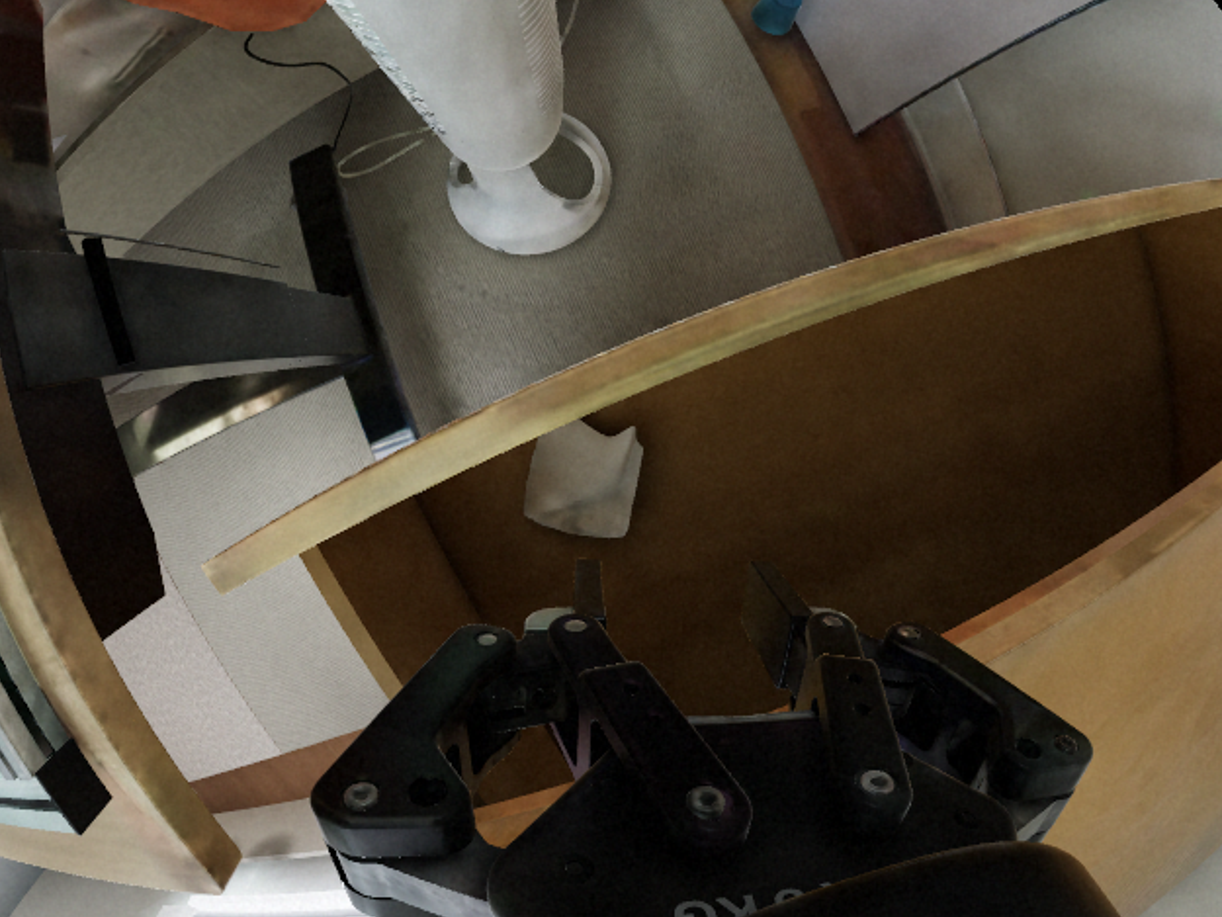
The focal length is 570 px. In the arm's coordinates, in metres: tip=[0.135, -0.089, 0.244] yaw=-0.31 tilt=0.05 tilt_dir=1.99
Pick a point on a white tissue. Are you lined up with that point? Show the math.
White tissue: pixel (597, 483)
Going straight down, the gripper lands at: (628, 459)
Offset right in the picture ≈ -0.019 m
Offset up in the picture ≈ -0.017 m
Picture right, in the arm's axes = (cos(yaw), sin(yaw)) = (cos(-0.31), sin(-0.31)) = (0.952, -0.305)
Picture up, in the arm's axes = (-sin(yaw), cos(yaw)) = (0.305, 0.952)
Move = offset right · picture right + offset up · picture up = -0.019 · (0.952, -0.305) + (-0.017) · (0.305, 0.952) = (-0.023, -0.010) m
Target = tip + move = (0.135, -0.089) + (-0.023, -0.010) = (0.112, -0.099) m
Distance to move = √((-0.023)² + (-0.010)²) = 0.025 m
Lined up (within 0.02 m)? 0.025 ≥ 0.02, so no
